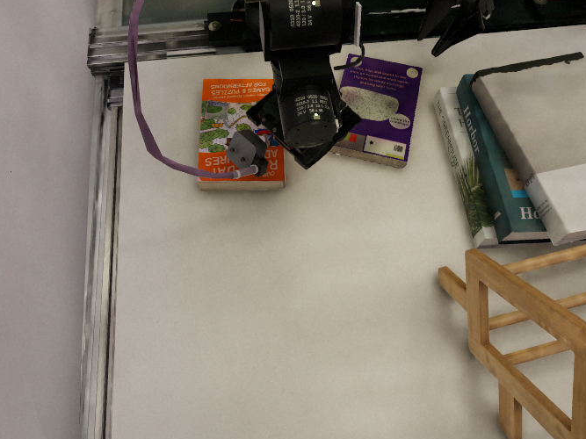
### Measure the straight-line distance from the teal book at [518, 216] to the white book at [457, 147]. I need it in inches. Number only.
5.8

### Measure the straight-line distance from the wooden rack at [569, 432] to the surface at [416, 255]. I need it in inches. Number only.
11.1

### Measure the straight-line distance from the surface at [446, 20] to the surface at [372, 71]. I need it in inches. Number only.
8.3

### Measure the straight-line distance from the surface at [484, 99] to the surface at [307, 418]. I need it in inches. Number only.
19.7

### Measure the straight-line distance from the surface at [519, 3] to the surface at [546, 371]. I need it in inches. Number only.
26.8

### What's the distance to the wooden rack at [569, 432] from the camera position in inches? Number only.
17.8

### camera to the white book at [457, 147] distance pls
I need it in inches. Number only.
28.3

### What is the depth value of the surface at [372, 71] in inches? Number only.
31.4

